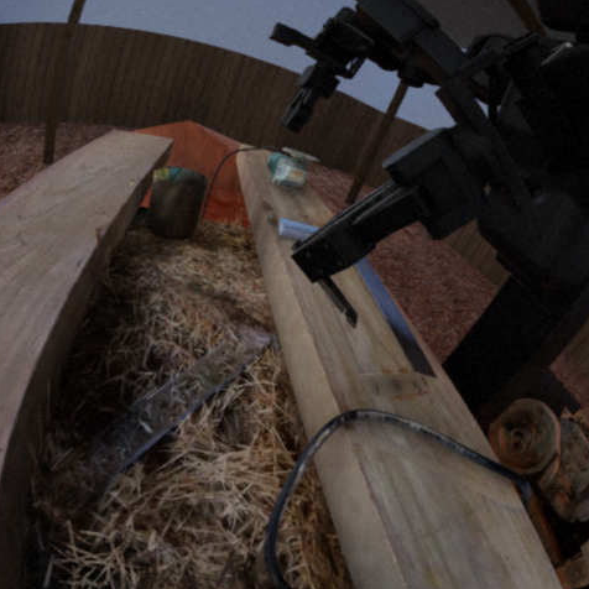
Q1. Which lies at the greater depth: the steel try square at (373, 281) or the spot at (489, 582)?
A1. steel try square at (373, 281)

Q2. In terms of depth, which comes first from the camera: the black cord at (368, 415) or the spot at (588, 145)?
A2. spot at (588, 145)

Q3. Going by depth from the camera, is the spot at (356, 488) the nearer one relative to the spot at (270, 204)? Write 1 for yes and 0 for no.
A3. 1

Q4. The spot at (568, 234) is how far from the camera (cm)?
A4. 30

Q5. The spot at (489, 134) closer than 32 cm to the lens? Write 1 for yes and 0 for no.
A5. 1

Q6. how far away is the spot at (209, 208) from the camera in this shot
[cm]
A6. 196

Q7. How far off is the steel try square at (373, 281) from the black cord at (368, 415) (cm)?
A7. 26

